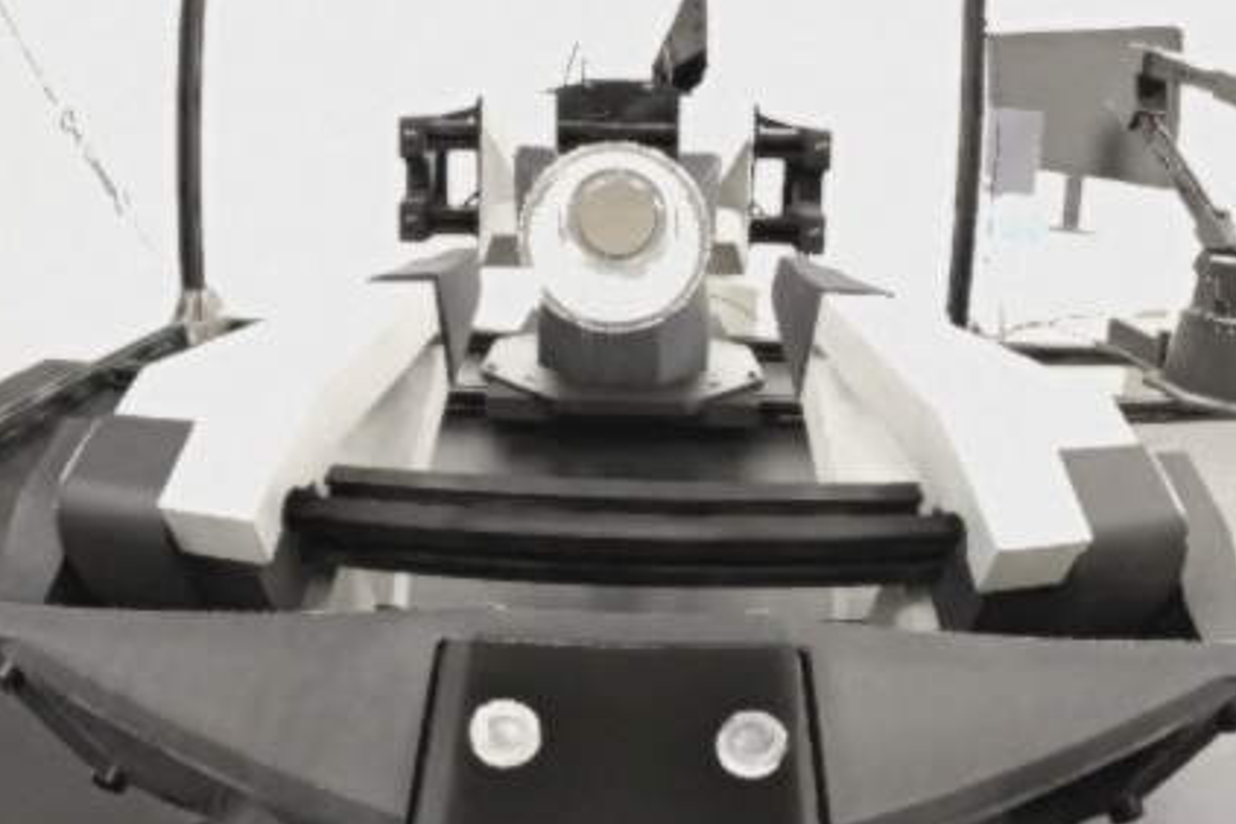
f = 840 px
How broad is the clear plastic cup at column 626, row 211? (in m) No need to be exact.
Somewhere near 0.04 m.
